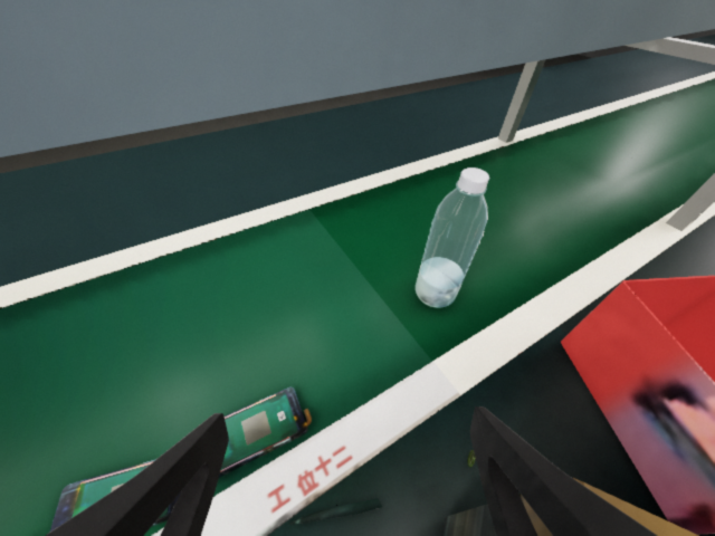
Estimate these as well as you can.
**How far does the spot at (51, 211) sit from the clear plastic bottle at pixel (459, 232)? Round it.**
~78 cm.

**Quick check: how far is the green circuit board at pixel (255, 432) from the spot at (669, 529)? Round it.**
~33 cm.

**I'm wondering how far the spot at (711, 231) is from the spot at (689, 523). Round it.**
~62 cm.

**For this image, determine the depth of the clear plastic bottle at pixel (459, 232). Round it.**
~35 cm.

**Distance from camera: which is greater, the spot at (51, 211) or the green circuit board at pixel (255, 432)?**
The spot at (51, 211).

**Can you measure the spot at (47, 44) to the spot at (469, 355)? Round it.**
~49 cm.

